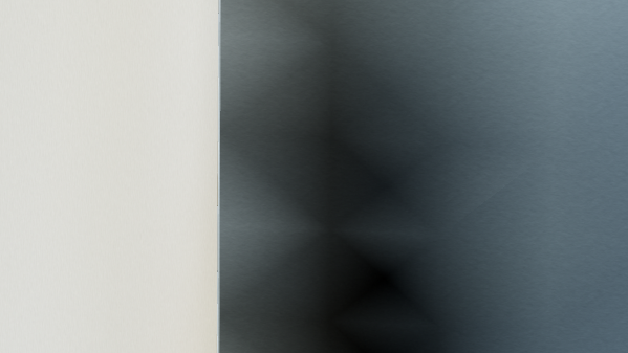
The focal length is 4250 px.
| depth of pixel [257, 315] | 3.20 m. |
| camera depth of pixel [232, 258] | 3.18 m. |
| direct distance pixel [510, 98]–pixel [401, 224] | 0.13 m. |
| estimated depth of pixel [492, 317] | 3.18 m. |
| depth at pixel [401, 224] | 3.16 m. |
